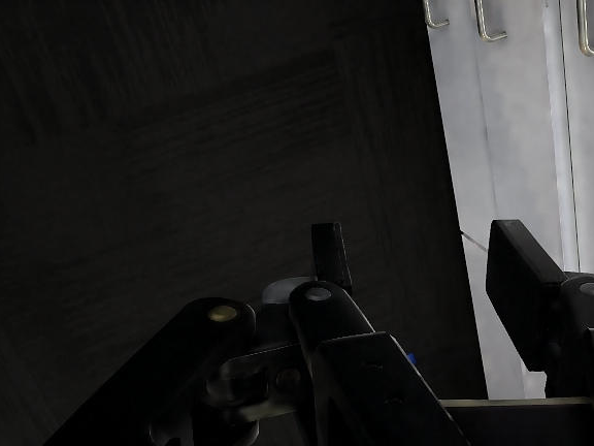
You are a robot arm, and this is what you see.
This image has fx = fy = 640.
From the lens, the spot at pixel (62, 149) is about 90 centimetres away.
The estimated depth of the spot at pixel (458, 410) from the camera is 10 centimetres.
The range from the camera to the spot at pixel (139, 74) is 90 centimetres.
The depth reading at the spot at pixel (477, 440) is 9 centimetres.
